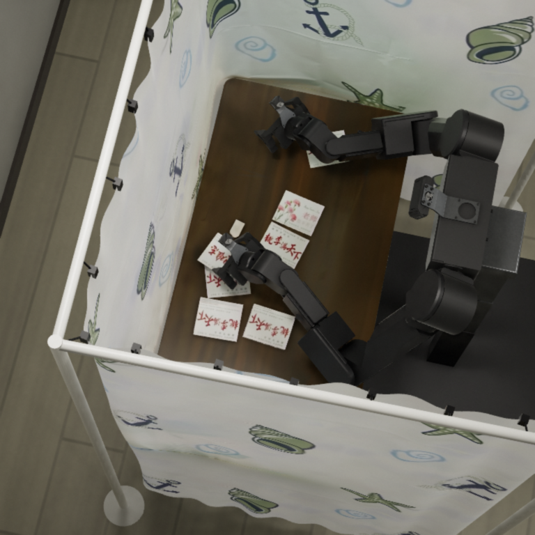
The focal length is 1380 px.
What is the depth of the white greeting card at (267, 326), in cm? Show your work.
True size ≈ 11.0 cm
Opposite edges: (248, 320), (290, 333)
Size in the image = √((290 - 248)² + (333 - 320)²) = 44 px
Distance = focal length · true size / size in the image = 1380 · 11.0 / 44 = 345.0 cm
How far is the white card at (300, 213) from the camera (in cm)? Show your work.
True size ≈ 10.9 cm
Opposite edges: (279, 204), (317, 221)
Size in the image = √((317 - 279)² + (221 - 204)²) = 42 px
Distance = focal length · true size / size in the image = 1380 · 10.9 / 42 = 358.1 cm
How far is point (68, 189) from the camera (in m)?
4.379
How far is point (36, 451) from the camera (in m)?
4.109
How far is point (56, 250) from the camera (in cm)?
431.3
